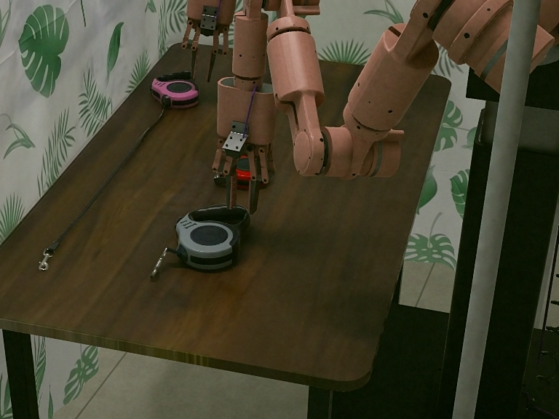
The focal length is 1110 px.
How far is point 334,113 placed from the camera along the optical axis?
211.6 cm

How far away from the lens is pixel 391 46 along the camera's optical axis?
1309mm

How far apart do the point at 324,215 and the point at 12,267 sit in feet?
1.63

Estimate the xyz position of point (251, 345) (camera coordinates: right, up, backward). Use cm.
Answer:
(-3.8, -18.4, -150.9)

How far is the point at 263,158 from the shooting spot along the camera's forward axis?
5.387 ft

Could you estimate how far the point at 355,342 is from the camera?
1.52m

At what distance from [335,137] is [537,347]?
95.4 centimetres

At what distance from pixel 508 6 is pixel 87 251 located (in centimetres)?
77.2

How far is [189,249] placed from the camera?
1.65 meters

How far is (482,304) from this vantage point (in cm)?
106.9

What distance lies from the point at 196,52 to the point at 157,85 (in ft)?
0.37

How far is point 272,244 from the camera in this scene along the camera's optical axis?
172.2 centimetres

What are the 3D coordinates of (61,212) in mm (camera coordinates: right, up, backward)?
(-349, -4, -1784)

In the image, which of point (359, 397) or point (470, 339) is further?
point (359, 397)

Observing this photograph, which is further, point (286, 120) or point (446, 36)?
point (286, 120)

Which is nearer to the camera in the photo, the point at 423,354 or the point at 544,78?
the point at 544,78

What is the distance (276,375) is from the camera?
4.829 ft
